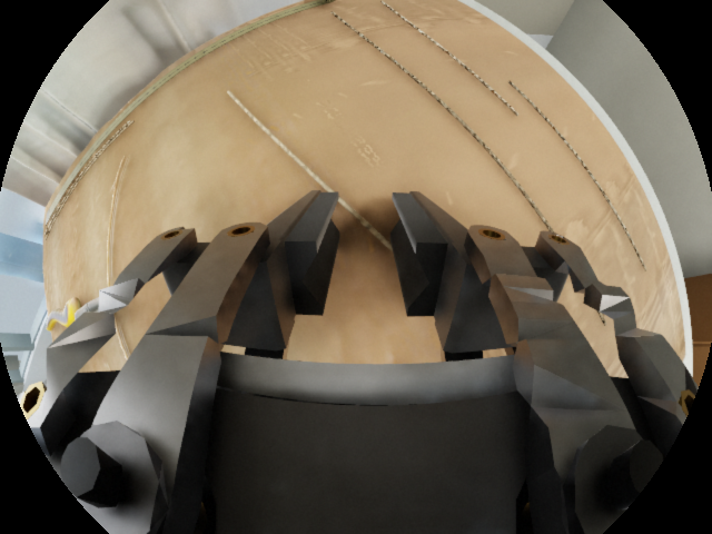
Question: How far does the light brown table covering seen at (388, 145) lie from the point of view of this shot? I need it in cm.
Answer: roughly 12.2 centimetres

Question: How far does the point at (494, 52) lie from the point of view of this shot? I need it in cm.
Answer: roughly 13.8 centimetres

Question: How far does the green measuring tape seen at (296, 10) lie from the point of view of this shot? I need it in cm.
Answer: roughly 15.1 centimetres

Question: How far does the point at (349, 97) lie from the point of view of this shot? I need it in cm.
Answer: roughly 12.8 centimetres

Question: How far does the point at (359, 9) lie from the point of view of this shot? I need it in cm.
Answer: roughly 15.1 centimetres

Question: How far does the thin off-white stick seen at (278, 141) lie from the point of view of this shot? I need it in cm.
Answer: roughly 12.0 centimetres

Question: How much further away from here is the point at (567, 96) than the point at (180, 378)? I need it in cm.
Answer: roughly 11.6 centimetres

